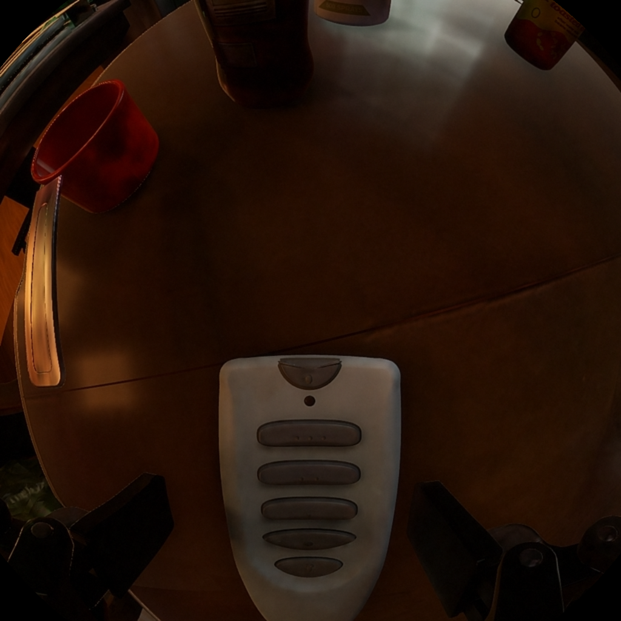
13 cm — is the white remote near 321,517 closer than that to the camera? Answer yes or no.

Yes.

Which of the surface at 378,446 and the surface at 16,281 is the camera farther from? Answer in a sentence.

It's the surface at 16,281.

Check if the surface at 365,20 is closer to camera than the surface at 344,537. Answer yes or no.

No.

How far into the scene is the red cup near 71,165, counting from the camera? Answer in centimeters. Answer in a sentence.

The camera is 6 cm from the red cup near 71,165.

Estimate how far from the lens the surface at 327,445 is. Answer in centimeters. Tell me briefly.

Close to 6 cm.

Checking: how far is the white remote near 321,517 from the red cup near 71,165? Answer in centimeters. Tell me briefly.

Straight line: 13 cm.

